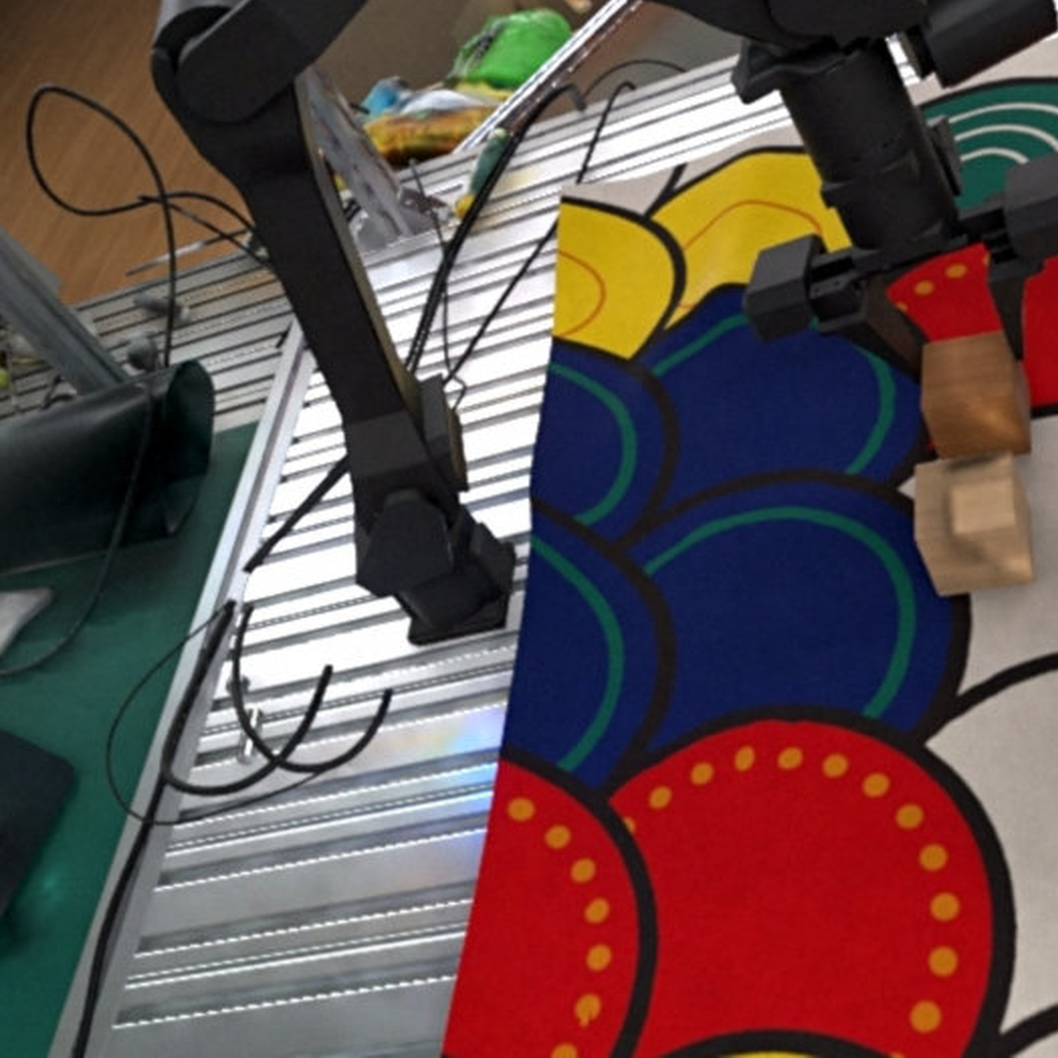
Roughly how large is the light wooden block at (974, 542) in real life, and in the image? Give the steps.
Real span ≈ 6.9 cm
Opposite edges: (963, 456), (981, 589)
Span in pixels = √((981 − 963)² + (589 − 456)²) = 134 px
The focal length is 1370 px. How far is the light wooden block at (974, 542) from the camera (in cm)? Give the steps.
Depth = focal length × real span / span in pixels = 1370 × 6.9 / 134 = 70.5 cm
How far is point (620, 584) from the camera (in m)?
0.81
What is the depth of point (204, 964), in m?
0.75
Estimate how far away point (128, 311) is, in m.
1.41
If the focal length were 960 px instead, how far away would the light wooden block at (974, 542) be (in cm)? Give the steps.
Depth = focal length × real span / span in pixels = 960 × 6.9 / 134 = 49.4 cm
